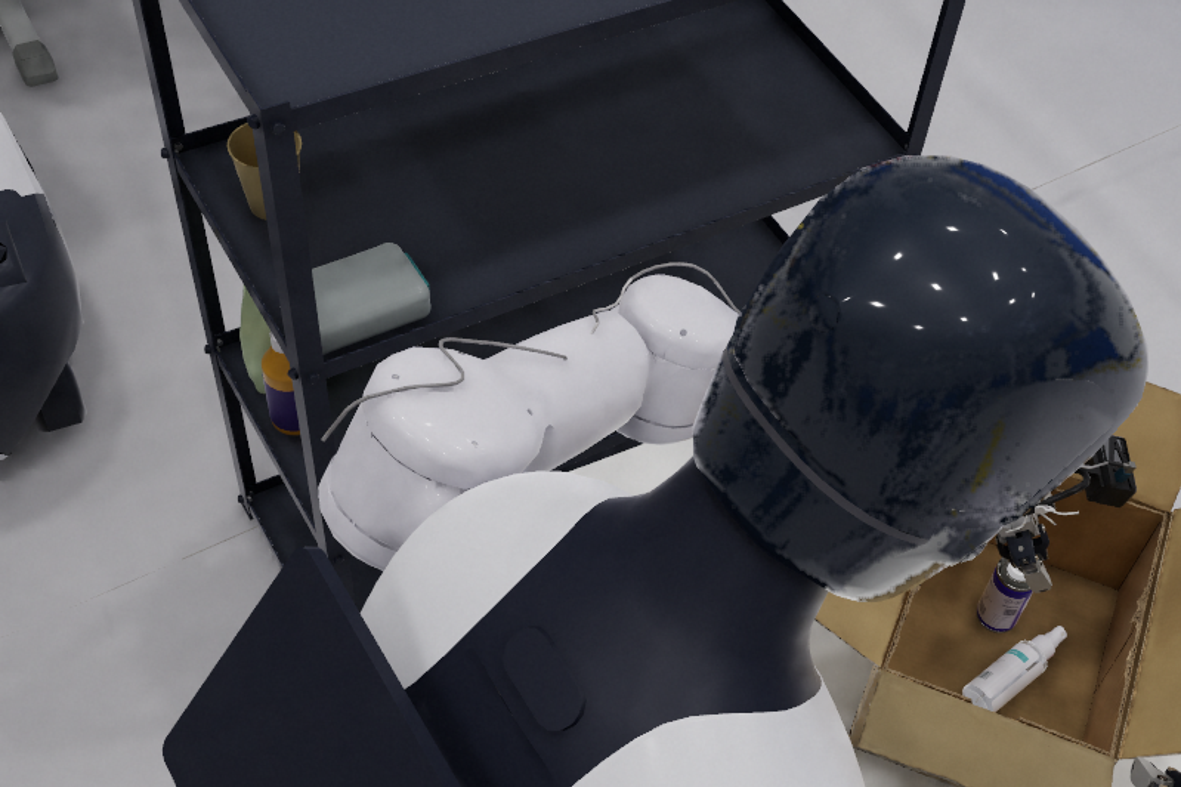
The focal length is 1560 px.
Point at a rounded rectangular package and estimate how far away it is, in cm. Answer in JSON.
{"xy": [368, 299], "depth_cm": 163.3}
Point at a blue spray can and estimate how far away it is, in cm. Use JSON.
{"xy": [989, 613], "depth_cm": 166.0}
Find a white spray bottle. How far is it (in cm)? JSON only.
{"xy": [1008, 684], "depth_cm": 160.3}
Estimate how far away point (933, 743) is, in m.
1.384
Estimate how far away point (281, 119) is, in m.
1.338
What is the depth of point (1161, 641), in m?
1.501
